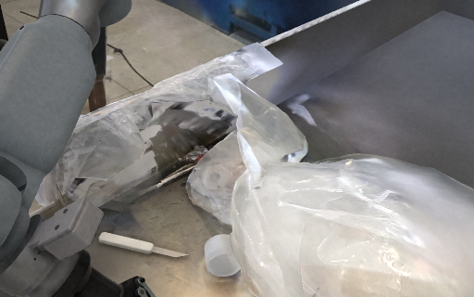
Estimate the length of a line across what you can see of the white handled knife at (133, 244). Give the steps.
Real size: about 13.8 cm
Edges: (99, 236), (182, 256)
Size in pixels = sqrt((182 - 99)^2 + (256 - 236)^2) = 85 px
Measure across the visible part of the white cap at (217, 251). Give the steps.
Real size: about 6.4 cm
Edges: (212, 236), (226, 276)
Size in pixels = sqrt((226 - 212)^2 + (276 - 236)^2) = 42 px
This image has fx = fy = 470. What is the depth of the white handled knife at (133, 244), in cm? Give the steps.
Depth = focal length * real size / size in pixels = 470 * 13.8 / 85 = 76.3 cm
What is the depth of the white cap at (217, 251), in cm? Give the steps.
Depth = focal length * real size / size in pixels = 470 * 6.4 / 42 = 71.6 cm
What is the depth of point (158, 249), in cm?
75.4
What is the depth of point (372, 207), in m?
0.59
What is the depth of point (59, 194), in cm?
74.9
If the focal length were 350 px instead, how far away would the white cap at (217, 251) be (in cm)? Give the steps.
Depth = focal length * real size / size in pixels = 350 * 6.4 / 42 = 53.3 cm
